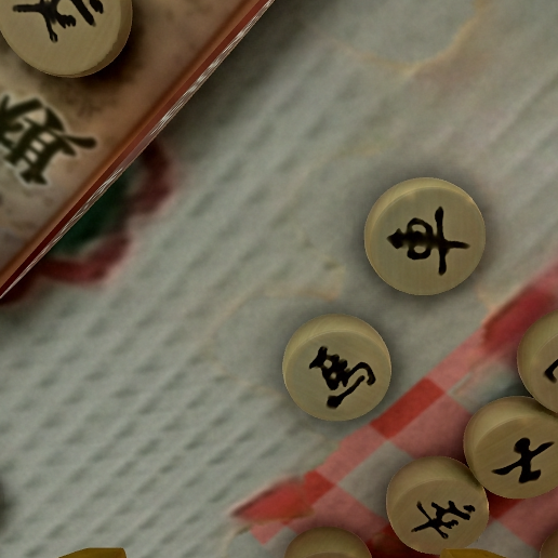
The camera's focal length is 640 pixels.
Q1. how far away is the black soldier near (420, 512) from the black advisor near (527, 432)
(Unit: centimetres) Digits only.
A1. 3.5

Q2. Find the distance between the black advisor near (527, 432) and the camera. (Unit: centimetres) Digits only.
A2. 16.0

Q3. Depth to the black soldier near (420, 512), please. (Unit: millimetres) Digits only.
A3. 169

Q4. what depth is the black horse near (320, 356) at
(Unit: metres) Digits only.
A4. 0.152

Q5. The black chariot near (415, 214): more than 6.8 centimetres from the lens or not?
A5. yes

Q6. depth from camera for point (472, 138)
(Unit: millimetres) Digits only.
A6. 144

